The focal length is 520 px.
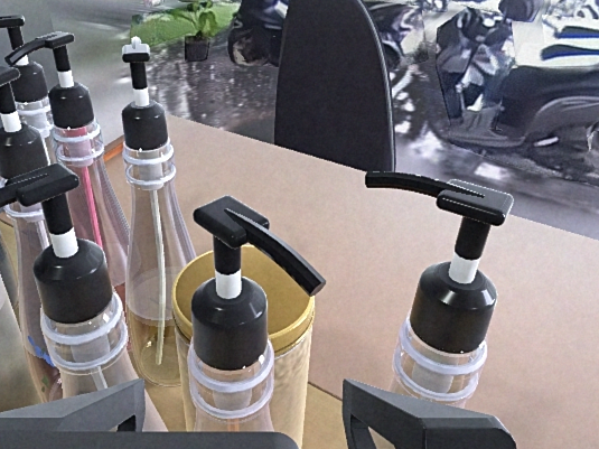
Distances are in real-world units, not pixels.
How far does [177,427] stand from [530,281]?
0.415 meters

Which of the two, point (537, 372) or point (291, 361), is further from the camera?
point (537, 372)

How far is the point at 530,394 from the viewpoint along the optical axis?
1.592ft

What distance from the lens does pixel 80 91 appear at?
35.5 cm

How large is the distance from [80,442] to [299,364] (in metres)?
0.229

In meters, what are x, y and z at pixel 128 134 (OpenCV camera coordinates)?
(-0.115, -0.060, 0.335)

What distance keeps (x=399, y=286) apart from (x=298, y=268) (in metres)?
0.456

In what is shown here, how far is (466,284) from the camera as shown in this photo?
20.4 centimetres

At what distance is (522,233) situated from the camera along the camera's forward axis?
689 millimetres

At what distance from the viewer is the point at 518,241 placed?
2.214 feet

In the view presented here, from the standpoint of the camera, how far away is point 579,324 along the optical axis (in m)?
0.562

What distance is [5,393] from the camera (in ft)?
1.236

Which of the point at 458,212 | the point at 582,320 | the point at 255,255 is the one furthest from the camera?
the point at 582,320

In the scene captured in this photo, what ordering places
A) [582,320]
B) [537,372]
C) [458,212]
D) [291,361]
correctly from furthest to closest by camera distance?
[582,320]
[537,372]
[291,361]
[458,212]

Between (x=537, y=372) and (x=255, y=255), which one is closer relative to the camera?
(x=255, y=255)

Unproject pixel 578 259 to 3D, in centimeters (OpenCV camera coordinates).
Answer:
(32.6, 4.0, 65.2)

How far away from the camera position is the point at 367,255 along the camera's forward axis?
0.633 metres

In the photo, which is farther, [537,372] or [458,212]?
[537,372]

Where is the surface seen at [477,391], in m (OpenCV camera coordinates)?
(0.155, 0.147, 0.484)

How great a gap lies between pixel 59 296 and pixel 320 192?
1.857 ft

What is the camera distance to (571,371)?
511 mm

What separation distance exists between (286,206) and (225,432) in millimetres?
608

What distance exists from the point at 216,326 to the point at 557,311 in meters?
0.493
